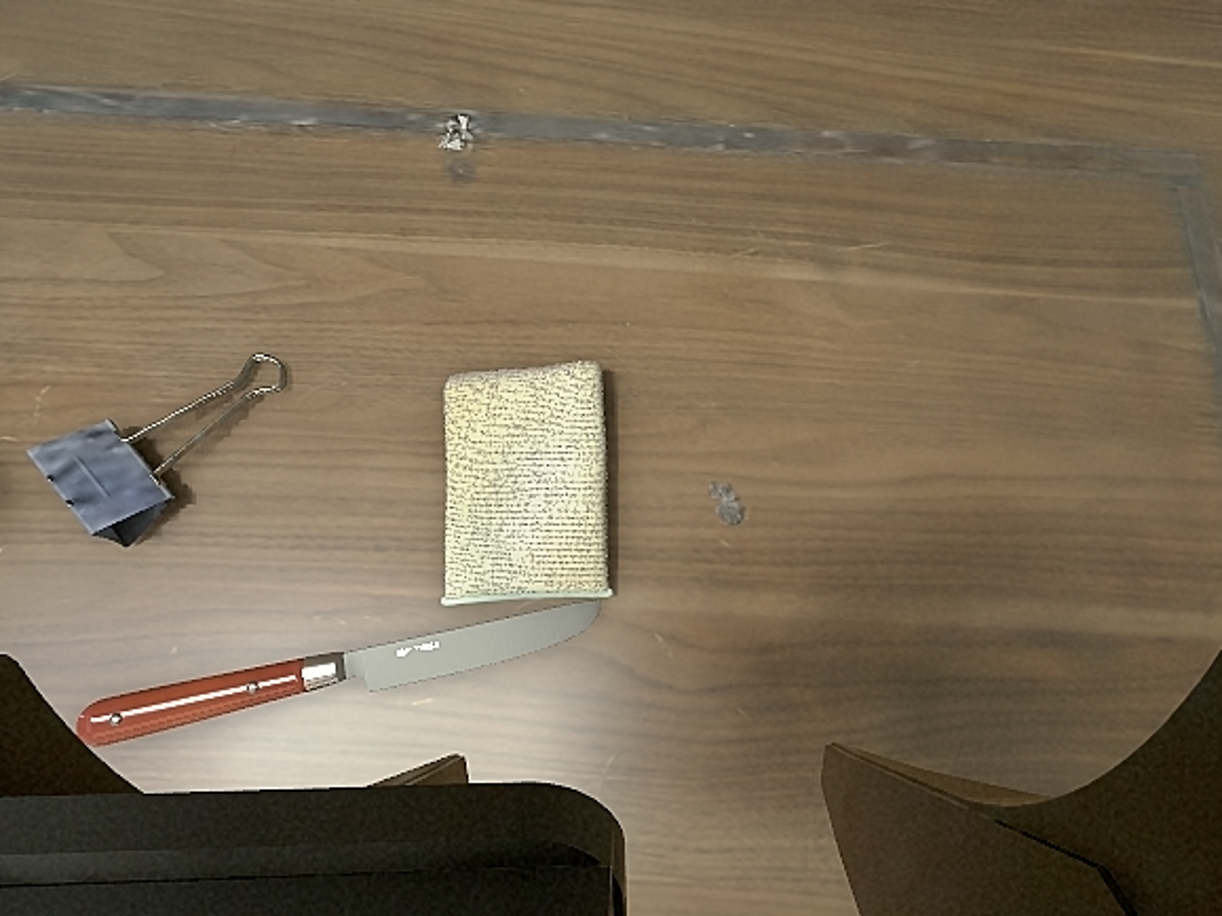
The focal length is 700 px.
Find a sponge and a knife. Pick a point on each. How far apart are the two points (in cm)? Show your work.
Sponge: at (501, 497), depth ≈ 31.1 cm
Knife: at (383, 668), depth ≈ 30.1 cm
Difference in the image plane ≈ 8.6 cm
Depth difference = 31.1 - 30.1 = 1.0 cm
Distance = sqrt(difference in the image plane^2 + depth difference^2) = sqrt(8.6^2 + 1.0^2) = 8.7 cm
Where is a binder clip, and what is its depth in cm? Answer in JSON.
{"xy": [117, 492], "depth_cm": 30.3}
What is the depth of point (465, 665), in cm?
30.4
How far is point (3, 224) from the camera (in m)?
0.361
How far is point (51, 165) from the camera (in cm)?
37.4
